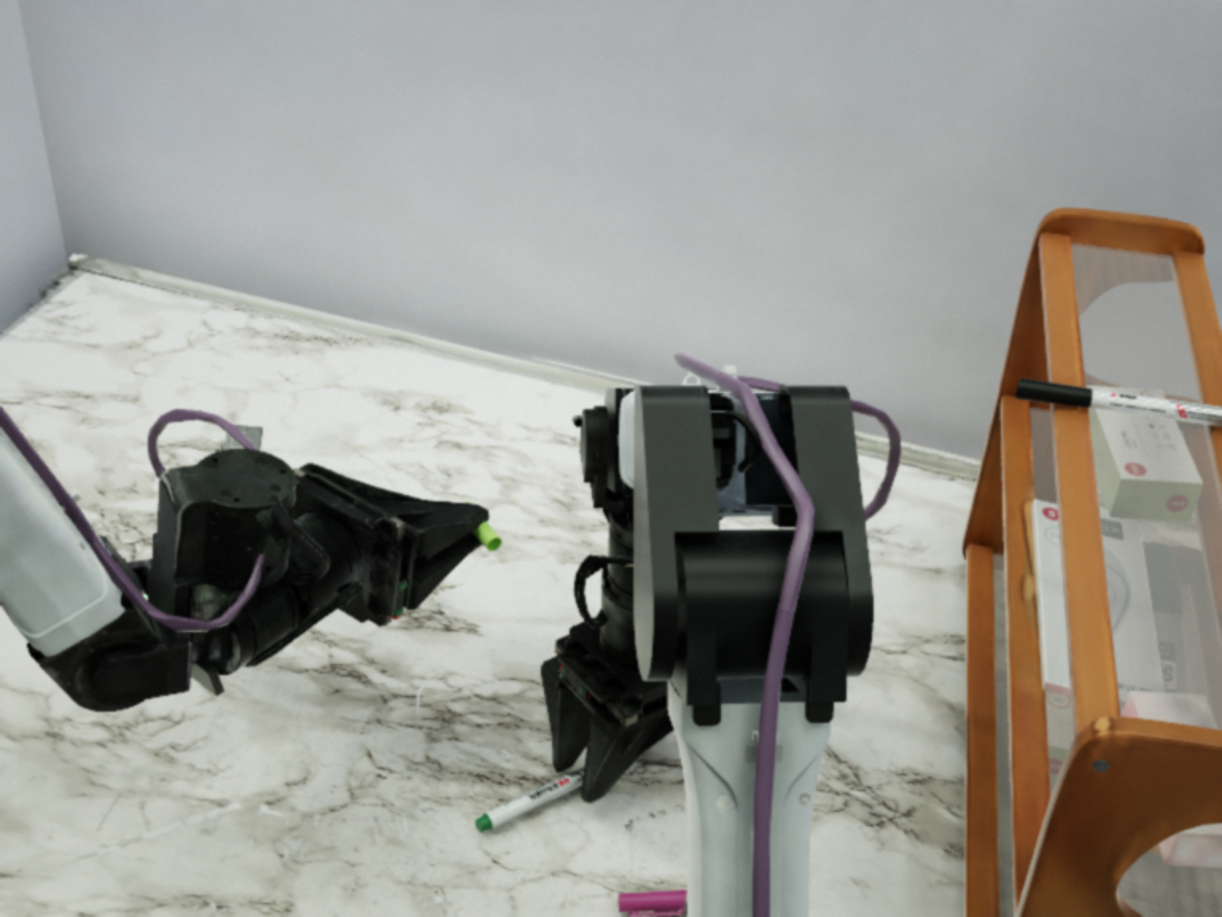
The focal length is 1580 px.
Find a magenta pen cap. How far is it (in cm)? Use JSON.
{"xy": [629, 905], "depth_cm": 95.3}
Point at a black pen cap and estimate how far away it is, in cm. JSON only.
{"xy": [1054, 395], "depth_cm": 88.9}
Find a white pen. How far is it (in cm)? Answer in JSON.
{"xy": [540, 799], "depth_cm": 101.6}
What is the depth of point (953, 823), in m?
1.029
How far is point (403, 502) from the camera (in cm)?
102.6
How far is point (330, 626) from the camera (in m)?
1.148
